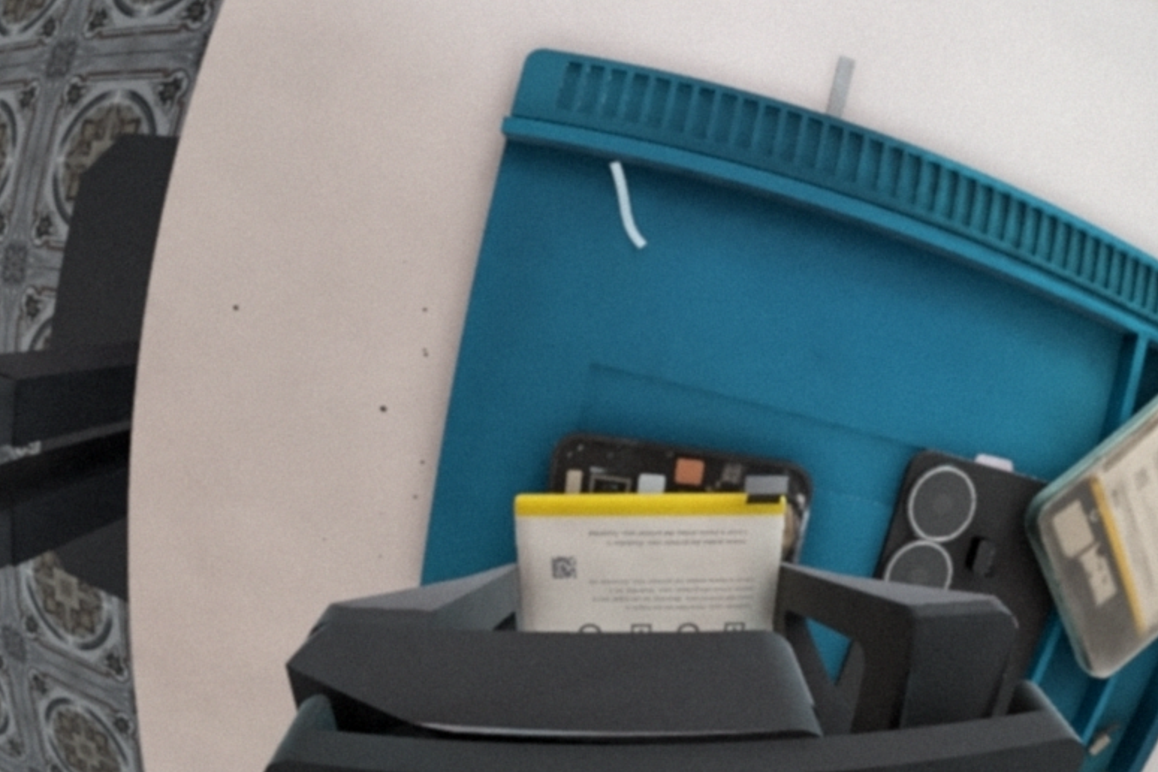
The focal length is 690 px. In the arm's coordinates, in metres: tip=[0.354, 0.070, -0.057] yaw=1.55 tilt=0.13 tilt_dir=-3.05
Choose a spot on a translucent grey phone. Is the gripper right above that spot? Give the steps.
Translucent grey phone: at (1143, 530)
Going straight down, the gripper lands at: (645, 558)
Error right in the image: about 0.166 m
Error up in the image: about 0.010 m
Image right, in the arm's axes = (cos(yaw), sin(yaw)) = (cos(1.55), sin(1.55)) = (0.021, 1.000)
Image up, in the arm's axes = (-sin(yaw), cos(yaw)) = (-1.000, 0.021)
Move = error right * image right + error up * image up = 0.166 * (0.021, 1.000) + 0.010 * (-1.000, 0.021) = (-0.007, 0.166) m
New position = tip + move = (0.354, 0.070) + (-0.007, 0.166) = (0.347, 0.236) m
Distance to move = sqrt((-0.007)^2 + 0.166^2) = 0.166 m
Lined up (within 0.02 m)? 0.166 >= 0.02, so no
